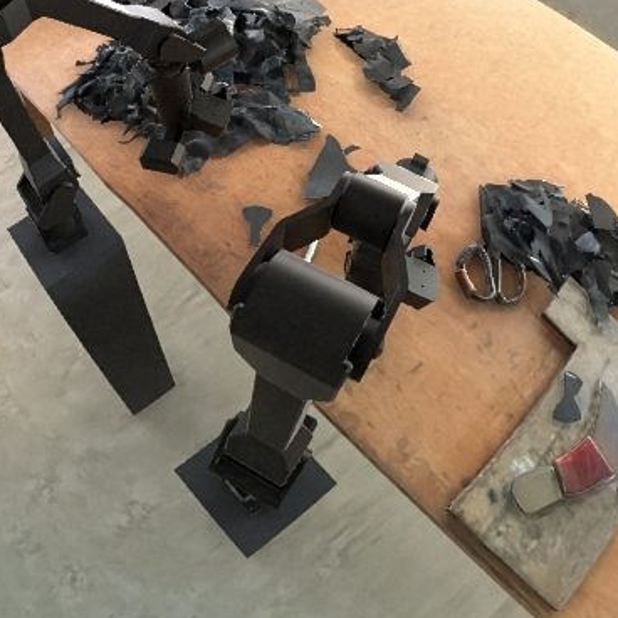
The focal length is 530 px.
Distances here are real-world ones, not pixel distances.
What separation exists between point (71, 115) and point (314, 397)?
2.600 ft

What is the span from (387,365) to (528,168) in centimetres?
47.6

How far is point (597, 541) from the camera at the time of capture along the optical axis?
599 mm

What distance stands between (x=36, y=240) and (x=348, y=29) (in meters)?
0.748

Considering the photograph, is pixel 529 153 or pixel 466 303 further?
pixel 529 153

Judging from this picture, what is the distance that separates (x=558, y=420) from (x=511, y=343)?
13.2cm

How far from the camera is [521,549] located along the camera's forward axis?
23.24 inches

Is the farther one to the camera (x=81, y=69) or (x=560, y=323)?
(x=81, y=69)

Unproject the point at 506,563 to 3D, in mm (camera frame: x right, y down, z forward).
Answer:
(252, 317, 583)

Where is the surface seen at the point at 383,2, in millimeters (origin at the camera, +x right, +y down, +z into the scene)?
(200, -707, 1093)

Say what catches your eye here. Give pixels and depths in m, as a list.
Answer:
- shears [471,249]: 0.776 m
- grey stone slab [563,533]: 0.602 m

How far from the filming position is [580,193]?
87.7 cm

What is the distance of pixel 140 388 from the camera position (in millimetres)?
1219

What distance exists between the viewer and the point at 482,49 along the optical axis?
1.045m

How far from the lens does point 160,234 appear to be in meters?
0.750

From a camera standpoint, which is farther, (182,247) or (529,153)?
(529,153)

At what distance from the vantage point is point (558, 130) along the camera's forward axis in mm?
949

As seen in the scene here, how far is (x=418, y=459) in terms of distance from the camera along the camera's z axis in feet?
2.120
